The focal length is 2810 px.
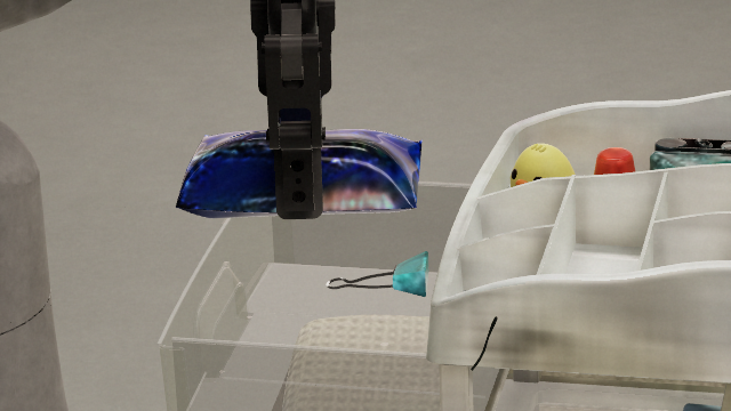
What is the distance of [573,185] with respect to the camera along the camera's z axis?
137.0 centimetres

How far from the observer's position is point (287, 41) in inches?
49.58

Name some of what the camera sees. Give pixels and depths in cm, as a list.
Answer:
- teal binder clip (410, 280): 147.8 cm

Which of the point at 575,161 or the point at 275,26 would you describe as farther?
the point at 575,161

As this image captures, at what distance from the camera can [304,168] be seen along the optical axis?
4.306ft

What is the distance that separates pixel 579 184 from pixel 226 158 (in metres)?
0.18

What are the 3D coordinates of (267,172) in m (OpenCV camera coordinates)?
(-0.046, -0.015, 1.330)

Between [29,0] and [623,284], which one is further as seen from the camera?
[29,0]

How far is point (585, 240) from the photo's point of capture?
1387 millimetres

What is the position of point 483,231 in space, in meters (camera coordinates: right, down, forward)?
(0.059, 0.013, 1.396)

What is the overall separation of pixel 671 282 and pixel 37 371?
0.36m

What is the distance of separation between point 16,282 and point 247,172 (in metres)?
0.15

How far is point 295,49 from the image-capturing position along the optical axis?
4.130 ft

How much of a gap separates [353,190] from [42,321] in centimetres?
20.3

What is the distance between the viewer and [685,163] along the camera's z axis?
1.40 m

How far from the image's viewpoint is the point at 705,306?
125.2 centimetres

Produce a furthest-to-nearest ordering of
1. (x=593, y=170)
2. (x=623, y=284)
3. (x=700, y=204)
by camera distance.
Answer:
(x=593, y=170) > (x=700, y=204) > (x=623, y=284)

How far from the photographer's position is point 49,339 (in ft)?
4.76
